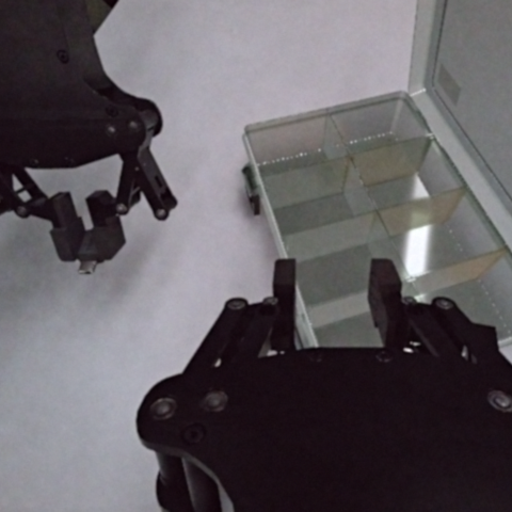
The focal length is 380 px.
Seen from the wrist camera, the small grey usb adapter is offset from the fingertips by 0.121 metres left.
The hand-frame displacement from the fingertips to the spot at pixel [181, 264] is 0.096 metres left, 0.056 metres down and 0.115 metres forward.
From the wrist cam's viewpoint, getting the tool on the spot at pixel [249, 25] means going up.
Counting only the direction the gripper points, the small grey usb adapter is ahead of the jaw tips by 0.055 metres.
